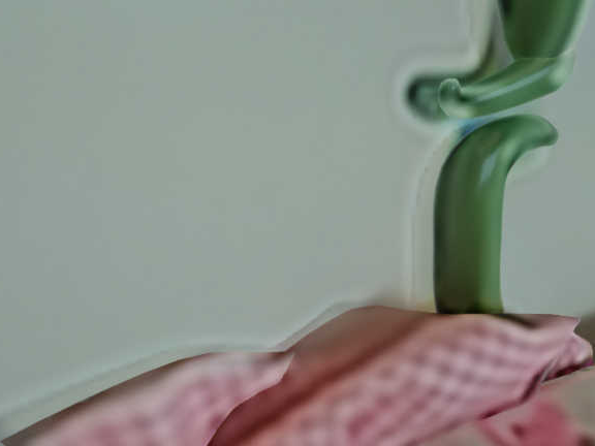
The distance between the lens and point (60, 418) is 11 cm.
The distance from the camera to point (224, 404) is 13 cm.
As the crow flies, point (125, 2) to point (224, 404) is 8 cm.
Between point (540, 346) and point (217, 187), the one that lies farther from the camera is point (540, 346).
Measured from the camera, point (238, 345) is 14 cm away.
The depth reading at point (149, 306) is 12 cm.
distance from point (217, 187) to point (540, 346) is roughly 9 cm
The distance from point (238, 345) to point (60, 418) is 4 cm.
